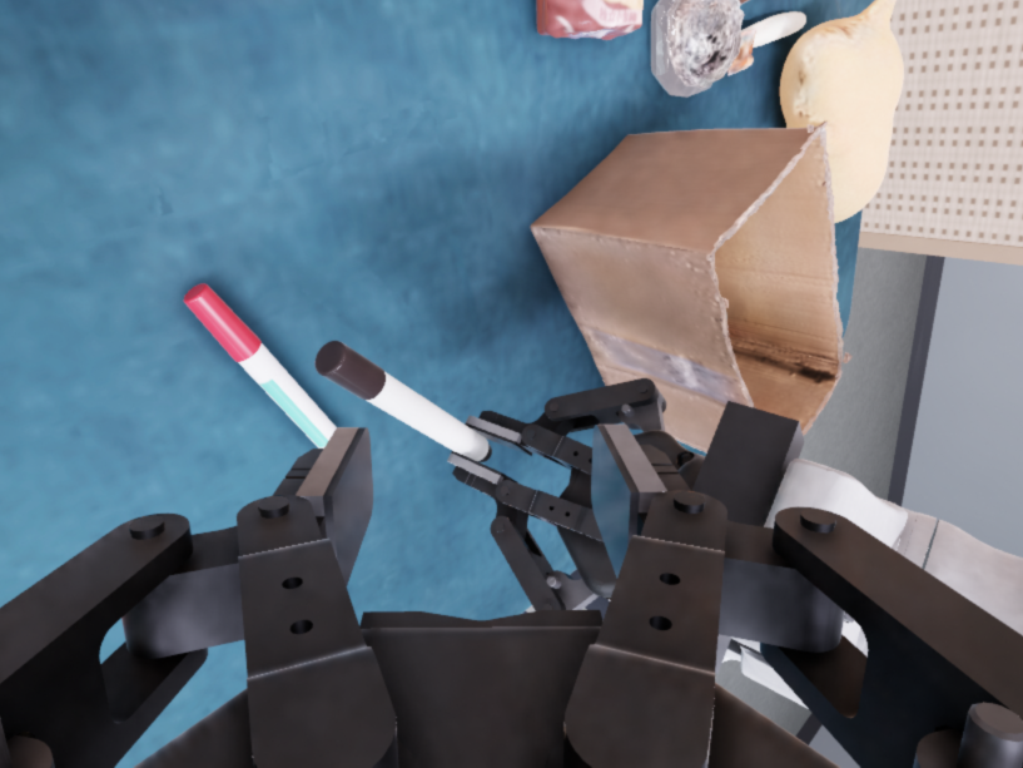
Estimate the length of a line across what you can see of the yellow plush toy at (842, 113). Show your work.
Actual size ~ 18.9 cm
Opposite edges: (842, 18), (842, 220)
Size in the image = 220 - 18 = 202 px
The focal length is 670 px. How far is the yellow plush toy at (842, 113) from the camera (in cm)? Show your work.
Distance from the camera = focal length * actual size / size in the image = 670 * 18.9 / 202 = 62.7 cm
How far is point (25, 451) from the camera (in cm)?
31.6
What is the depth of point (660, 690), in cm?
6.1
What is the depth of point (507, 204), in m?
0.477
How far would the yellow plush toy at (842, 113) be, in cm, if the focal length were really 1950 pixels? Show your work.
Distance from the camera = focal length * actual size / size in the image = 1950 * 18.9 / 202 = 182.5 cm
